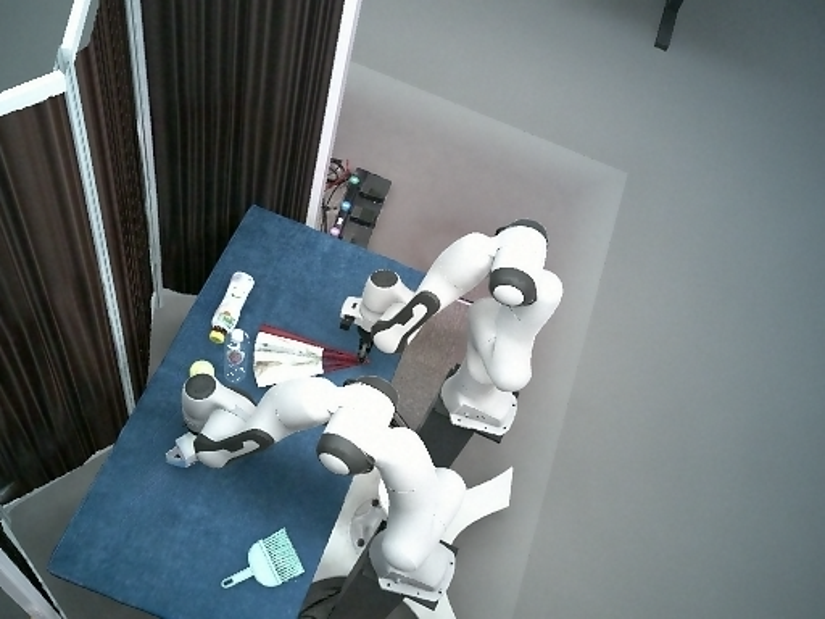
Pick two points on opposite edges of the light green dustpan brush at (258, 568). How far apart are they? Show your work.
True size ≈ 10.3 cm
Opposite edges: (249, 548), (267, 586)
Apparent size = √((267 − 249)² + (586 − 548)²) = 42 px
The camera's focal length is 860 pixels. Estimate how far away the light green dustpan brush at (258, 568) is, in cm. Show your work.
Depth = focal length × true size ÷ apparent size = 860 × 10.3 ÷ 42 = 210.9 cm
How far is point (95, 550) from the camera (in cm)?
207.0
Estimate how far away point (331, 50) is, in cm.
213.5
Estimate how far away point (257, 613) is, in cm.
207.6
